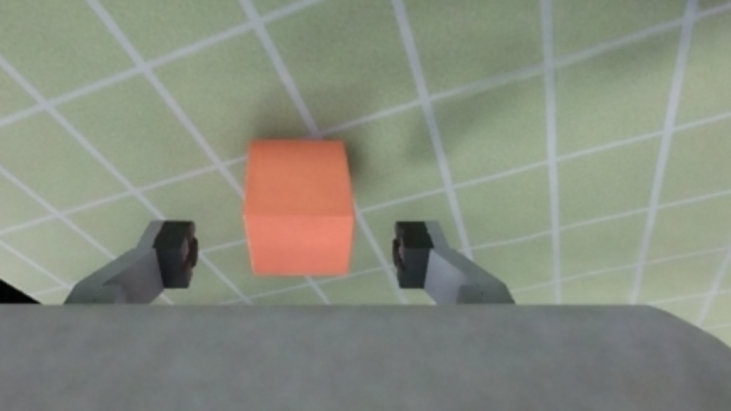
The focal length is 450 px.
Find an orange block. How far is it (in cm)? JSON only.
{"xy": [300, 190], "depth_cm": 14.4}
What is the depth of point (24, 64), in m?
0.139
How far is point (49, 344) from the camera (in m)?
0.100
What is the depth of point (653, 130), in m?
0.160
